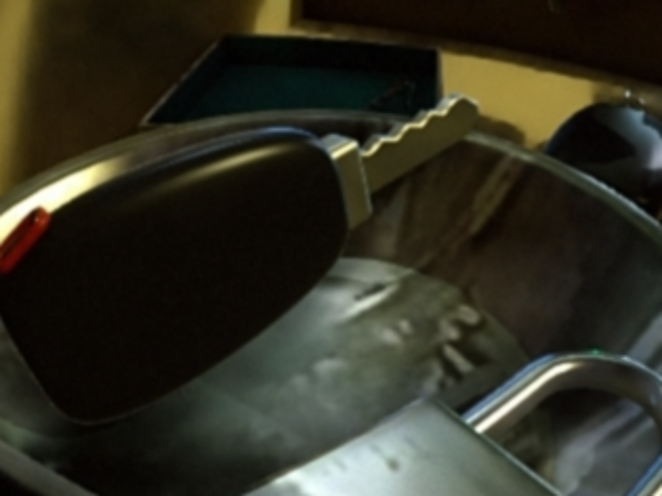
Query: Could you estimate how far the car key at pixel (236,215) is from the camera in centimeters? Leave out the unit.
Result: 7.6
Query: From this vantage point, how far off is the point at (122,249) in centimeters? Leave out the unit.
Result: 6.7
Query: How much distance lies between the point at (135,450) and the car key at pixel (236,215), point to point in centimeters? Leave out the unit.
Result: 3.6
